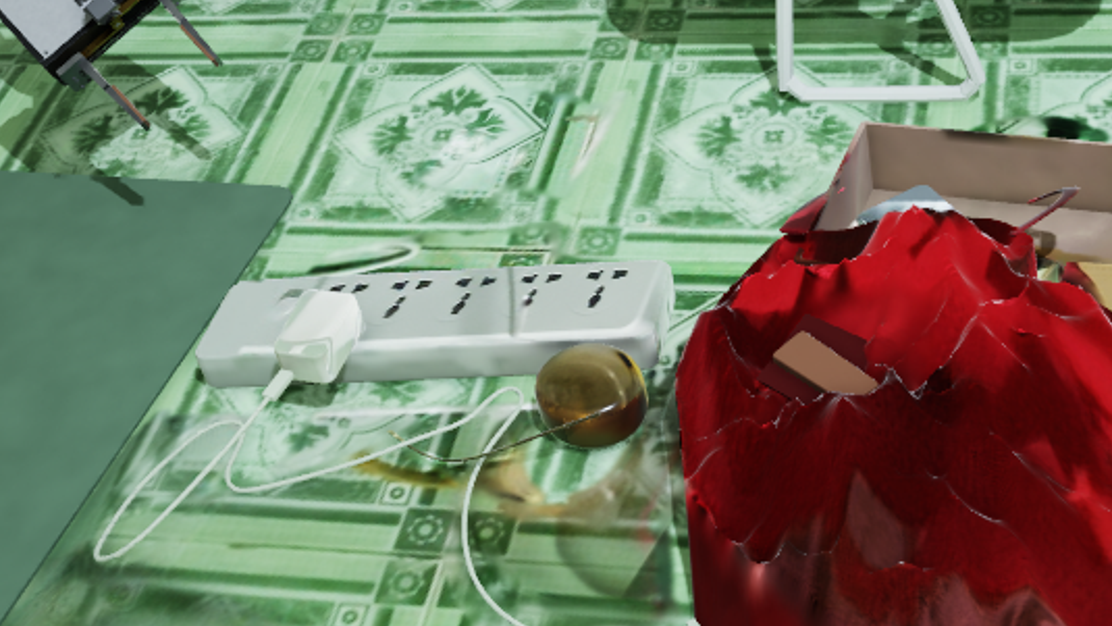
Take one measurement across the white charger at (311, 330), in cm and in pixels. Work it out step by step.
Real size ≈ 5.5 cm
Edges: (288, 318), (348, 351)
Size in the image = √((348 − 288)² + (351 − 318)²) = 68 px
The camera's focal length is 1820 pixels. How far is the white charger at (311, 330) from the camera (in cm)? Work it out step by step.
Distance = focal length × real size ÷ size in the image = 1820 × 5.5 ÷ 68 = 147.2 cm
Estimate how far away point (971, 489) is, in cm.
120.0
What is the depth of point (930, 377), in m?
1.255
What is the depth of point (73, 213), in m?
1.706
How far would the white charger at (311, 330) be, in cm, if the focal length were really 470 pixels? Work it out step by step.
Distance = focal length × real size ÷ size in the image = 470 × 5.5 ÷ 68 = 38.0 cm
